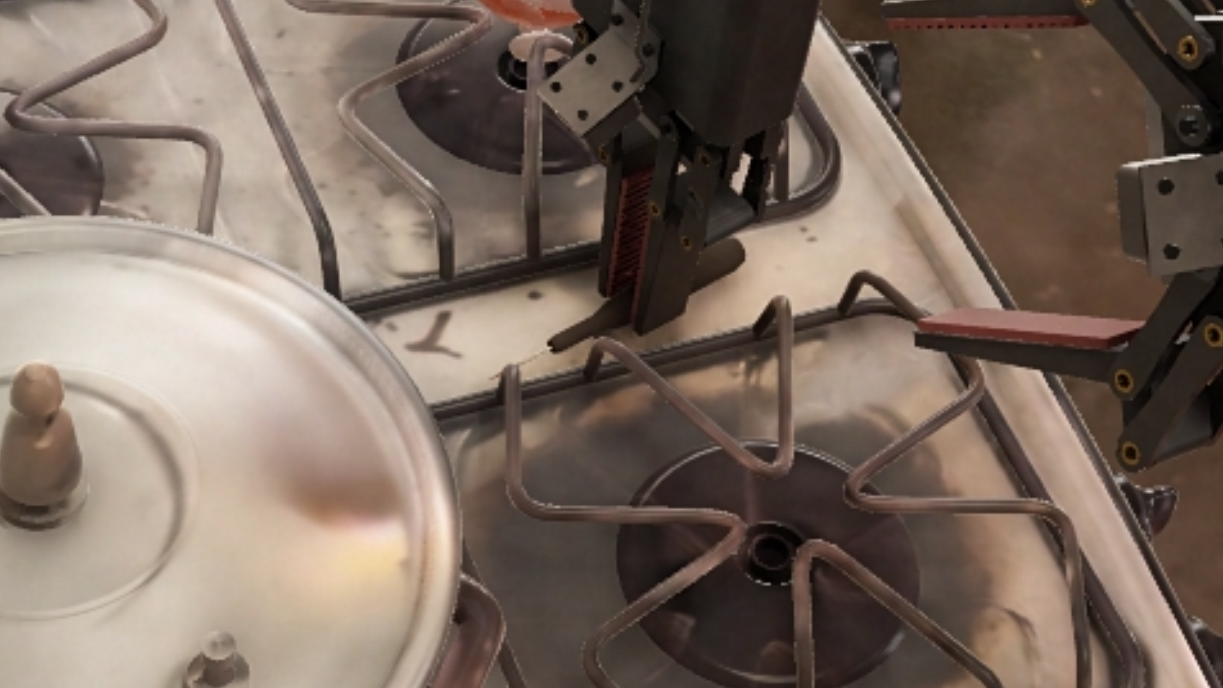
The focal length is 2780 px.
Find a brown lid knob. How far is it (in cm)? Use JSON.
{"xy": [50, 465], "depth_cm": 79.1}
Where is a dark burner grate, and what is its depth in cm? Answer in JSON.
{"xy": [510, 394], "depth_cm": 102.0}
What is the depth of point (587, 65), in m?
0.989
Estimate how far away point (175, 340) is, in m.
0.878
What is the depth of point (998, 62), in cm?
257.8
